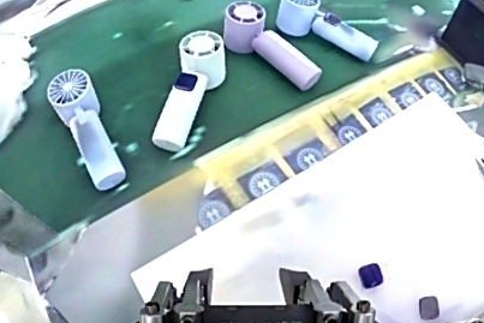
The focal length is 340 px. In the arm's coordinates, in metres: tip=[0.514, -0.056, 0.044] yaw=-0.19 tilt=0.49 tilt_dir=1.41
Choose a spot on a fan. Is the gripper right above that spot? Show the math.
Fan: pixel (252, 39)
Where the gripper would land: (243, 289)
Offset right in the picture ≈ 0.012 m
Offset up in the picture ≈ 0.316 m
Picture right, in the arm's axes = (cos(yaw), sin(yaw)) = (cos(-0.19), sin(-0.19)) = (0.982, -0.189)
Picture up, in the arm's axes = (-sin(yaw), cos(yaw)) = (0.189, 0.982)
Move = offset right · picture right + offset up · picture up = 0.012 · (0.982, -0.189) + 0.316 · (0.189, 0.982) = (0.072, 0.308) m
Target = tip + move = (0.514, -0.056) + (0.072, 0.308) = (0.586, 0.252) m
Length of the move = √(0.072² + 0.308²) = 0.316 m
Lined up (within 0.02 m)? 0.316 ≥ 0.02, so no
